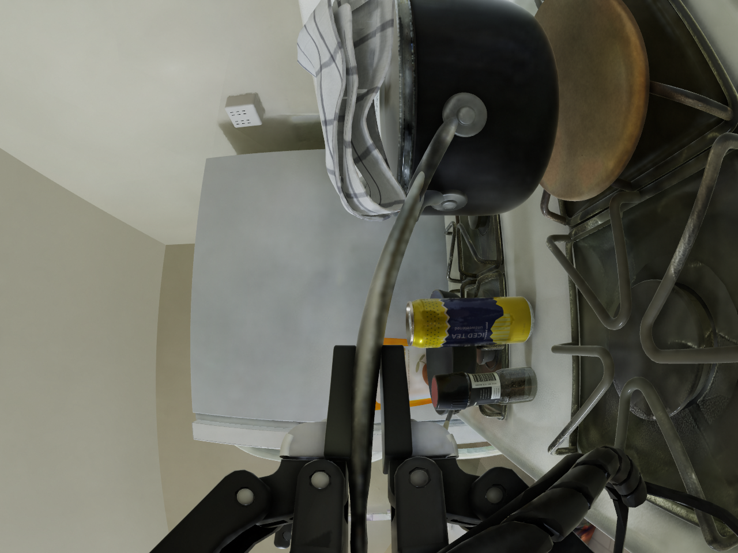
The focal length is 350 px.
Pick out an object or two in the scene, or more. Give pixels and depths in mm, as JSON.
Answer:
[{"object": "white checkered towel", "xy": [335, 56], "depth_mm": 163}, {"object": "grate", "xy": [619, 202], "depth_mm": 187}, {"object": "small glass spice jar", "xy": [524, 383], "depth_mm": 354}, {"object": "black pot", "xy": [497, 85], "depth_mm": 146}]

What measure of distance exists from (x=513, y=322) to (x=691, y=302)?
0.753ft

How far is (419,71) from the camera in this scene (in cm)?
14.5

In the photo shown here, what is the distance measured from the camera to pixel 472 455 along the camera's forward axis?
75.3cm

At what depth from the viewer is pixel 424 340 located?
37.1cm

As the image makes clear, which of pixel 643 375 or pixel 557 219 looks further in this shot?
pixel 557 219

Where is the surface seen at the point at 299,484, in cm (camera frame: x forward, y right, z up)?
(7.3, -1.7, -5.0)

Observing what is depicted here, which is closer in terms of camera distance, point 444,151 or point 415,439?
point 415,439

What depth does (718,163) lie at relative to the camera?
9.8 cm

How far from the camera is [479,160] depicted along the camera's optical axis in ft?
0.558

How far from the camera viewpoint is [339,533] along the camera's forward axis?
64 millimetres

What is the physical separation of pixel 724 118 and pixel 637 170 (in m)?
0.099

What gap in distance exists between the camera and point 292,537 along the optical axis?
6.3 centimetres

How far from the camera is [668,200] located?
0.553 ft

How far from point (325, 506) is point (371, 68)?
0.178 metres

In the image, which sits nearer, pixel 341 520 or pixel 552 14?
pixel 341 520

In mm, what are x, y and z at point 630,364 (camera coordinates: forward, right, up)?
(192, 184, -62)

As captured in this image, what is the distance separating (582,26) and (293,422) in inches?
33.17
